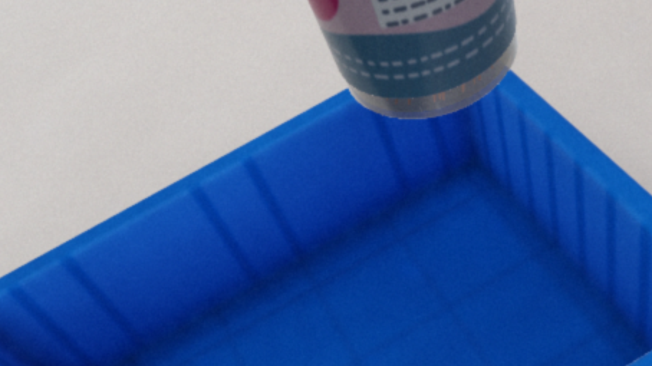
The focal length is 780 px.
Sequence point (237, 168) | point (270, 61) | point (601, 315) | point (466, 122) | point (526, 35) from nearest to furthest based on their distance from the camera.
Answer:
point (601, 315)
point (237, 168)
point (466, 122)
point (526, 35)
point (270, 61)

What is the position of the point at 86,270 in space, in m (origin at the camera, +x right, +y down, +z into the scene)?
(-0.098, 0.036, 0.324)

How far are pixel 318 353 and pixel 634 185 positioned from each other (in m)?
0.15

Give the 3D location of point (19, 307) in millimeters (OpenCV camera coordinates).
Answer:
(-124, 50, 322)

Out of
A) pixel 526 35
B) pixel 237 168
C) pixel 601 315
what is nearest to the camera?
pixel 601 315

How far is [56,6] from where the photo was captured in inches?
24.24

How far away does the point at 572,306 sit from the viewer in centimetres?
30.8

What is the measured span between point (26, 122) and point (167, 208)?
24.6 cm

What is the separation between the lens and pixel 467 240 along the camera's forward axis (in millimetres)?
345

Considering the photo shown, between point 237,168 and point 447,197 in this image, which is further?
point 447,197

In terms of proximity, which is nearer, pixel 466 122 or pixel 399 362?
pixel 399 362

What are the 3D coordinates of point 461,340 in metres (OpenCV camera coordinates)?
(0.055, 0.063, 0.314)

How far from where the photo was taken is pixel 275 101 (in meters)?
0.46

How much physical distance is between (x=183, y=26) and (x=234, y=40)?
0.171 feet

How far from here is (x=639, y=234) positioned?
250 mm

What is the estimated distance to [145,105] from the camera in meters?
0.49

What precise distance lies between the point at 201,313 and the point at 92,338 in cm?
4.8

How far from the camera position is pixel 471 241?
0.34m

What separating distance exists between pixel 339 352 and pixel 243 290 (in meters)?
0.06

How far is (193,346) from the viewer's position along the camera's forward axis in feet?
1.16

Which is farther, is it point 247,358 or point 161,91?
point 161,91

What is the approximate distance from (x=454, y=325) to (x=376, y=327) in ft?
0.11

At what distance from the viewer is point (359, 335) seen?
0.33 metres
